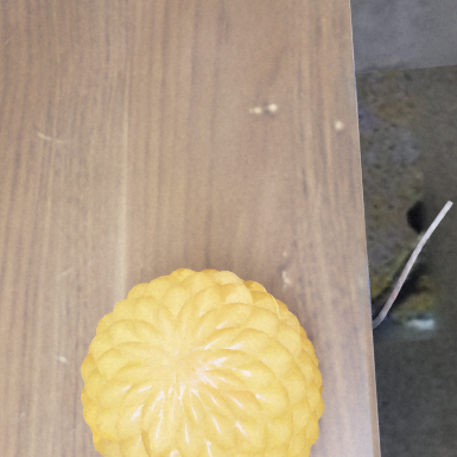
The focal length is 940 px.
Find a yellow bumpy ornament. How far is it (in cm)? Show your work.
Position in the image: (202, 344)
Edges: (82, 391), (322, 391)
Size in pixels = 322 - 82 = 240 px
Physical size ≈ 8.4 cm
Depth = focal length · physical size / size in pixels = 940 · 8.4 / 240 = 32.9 cm
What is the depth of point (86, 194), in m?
0.444
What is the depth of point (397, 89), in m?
1.397
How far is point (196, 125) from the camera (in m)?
0.446
